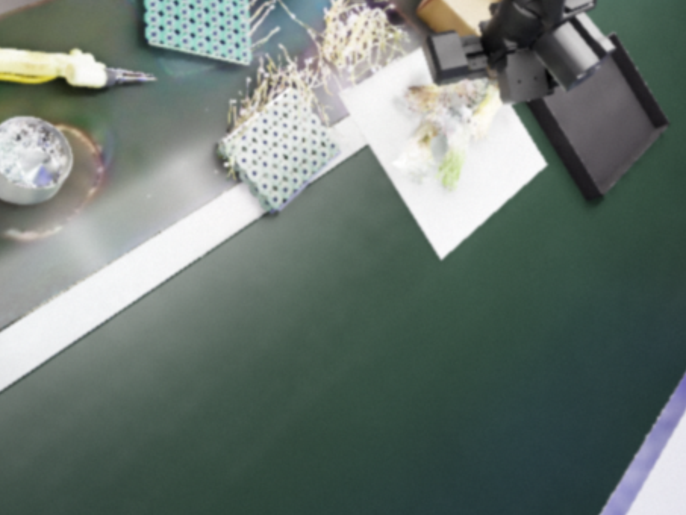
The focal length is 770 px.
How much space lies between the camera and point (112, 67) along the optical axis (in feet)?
2.605

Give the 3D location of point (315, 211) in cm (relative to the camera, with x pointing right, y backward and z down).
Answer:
(-3.3, -90.2, -5.6)

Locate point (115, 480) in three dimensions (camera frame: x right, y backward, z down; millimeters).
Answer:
(-205, -703, 200)

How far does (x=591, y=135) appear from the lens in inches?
49.25

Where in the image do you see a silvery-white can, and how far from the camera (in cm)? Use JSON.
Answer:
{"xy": [11, 155], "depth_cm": 68.4}

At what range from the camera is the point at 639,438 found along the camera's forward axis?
1.136m

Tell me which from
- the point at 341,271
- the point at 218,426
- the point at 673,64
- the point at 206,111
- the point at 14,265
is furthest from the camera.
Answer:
the point at 673,64

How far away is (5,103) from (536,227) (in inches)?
28.86

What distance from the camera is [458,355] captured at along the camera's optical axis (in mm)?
975

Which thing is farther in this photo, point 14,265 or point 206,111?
point 206,111

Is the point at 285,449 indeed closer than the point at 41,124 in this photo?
No

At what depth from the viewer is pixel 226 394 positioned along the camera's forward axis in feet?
2.573

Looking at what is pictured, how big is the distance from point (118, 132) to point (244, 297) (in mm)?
217

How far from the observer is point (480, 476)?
3.115 ft

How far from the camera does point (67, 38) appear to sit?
2.532ft

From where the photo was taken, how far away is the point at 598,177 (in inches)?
48.55

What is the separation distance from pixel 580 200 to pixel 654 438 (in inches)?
14.26

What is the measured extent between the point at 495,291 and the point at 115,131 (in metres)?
0.540
